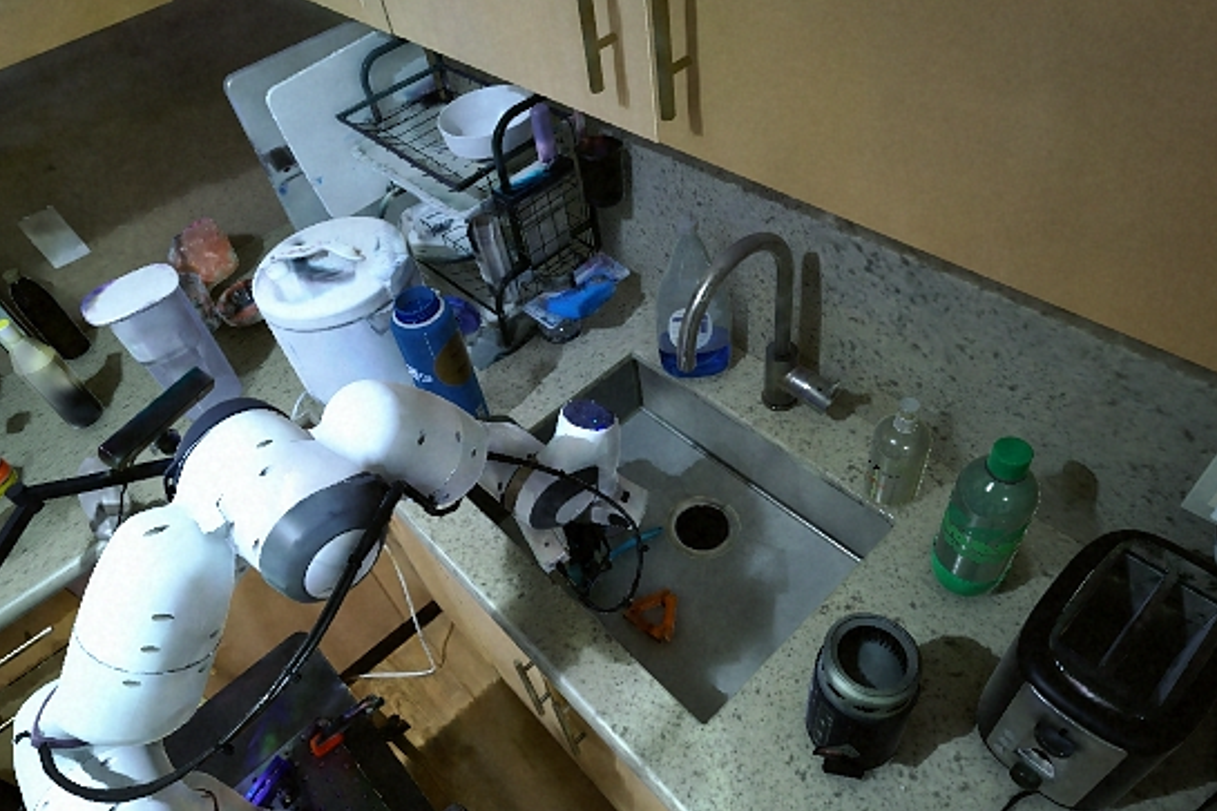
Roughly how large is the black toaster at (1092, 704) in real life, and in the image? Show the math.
Actual span ≈ 28.7 cm
Edge pixels: (1038, 792), (1188, 552)
Span in pixels = √((1188 − 1038)² + (792 − 552)²) = 283 px
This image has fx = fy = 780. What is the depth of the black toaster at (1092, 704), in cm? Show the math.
Depth = focal length × actual span / span in pixels = 780 × 28.7 / 283 = 79.1 cm
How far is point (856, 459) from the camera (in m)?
1.152
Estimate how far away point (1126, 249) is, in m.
0.440
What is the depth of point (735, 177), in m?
1.105
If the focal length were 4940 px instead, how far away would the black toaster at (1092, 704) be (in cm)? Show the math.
Depth = focal length × actual span / span in pixels = 4940 × 28.7 / 283 = 501.0 cm
